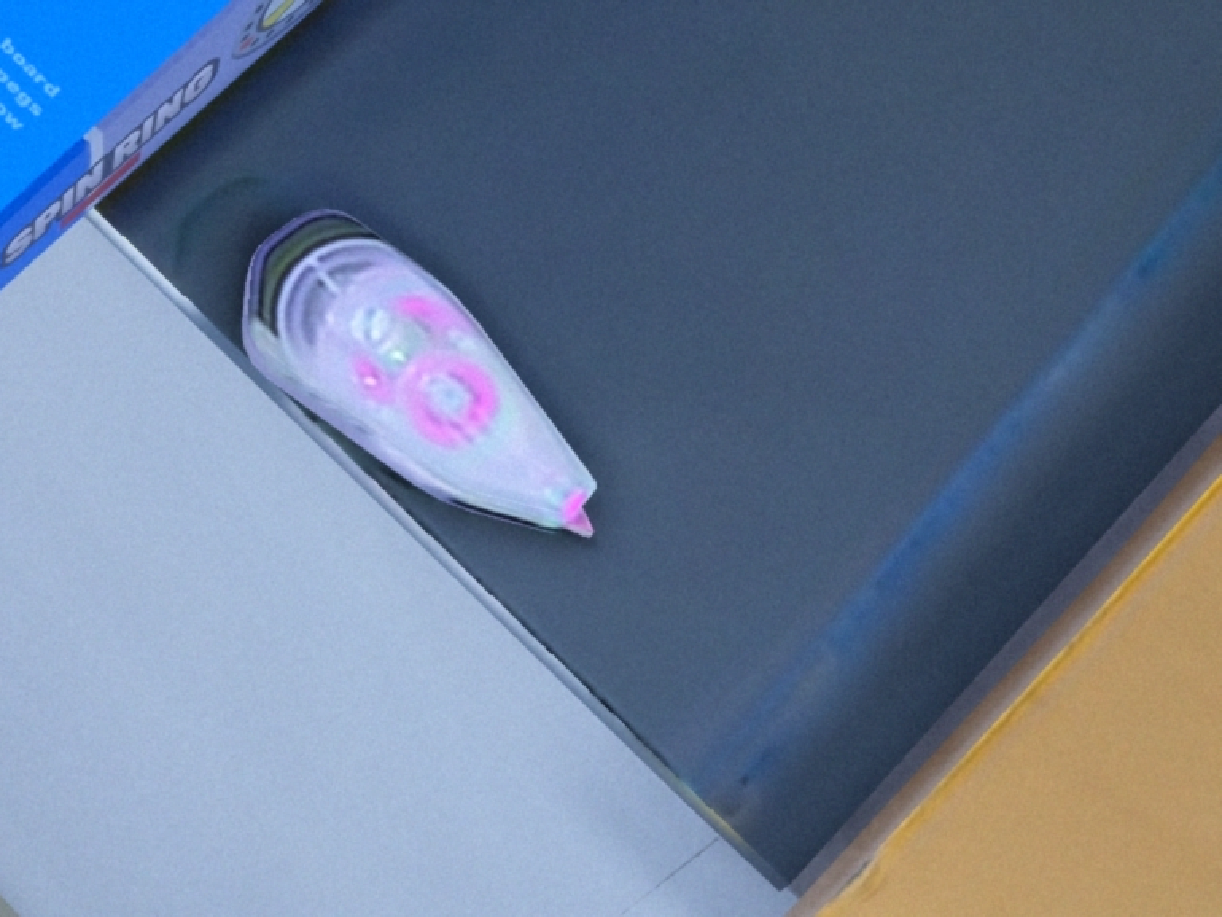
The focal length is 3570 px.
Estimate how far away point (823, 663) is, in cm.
85.7
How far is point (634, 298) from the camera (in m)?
0.876
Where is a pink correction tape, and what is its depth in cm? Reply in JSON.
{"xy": [419, 403], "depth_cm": 84.5}
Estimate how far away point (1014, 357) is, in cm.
88.6
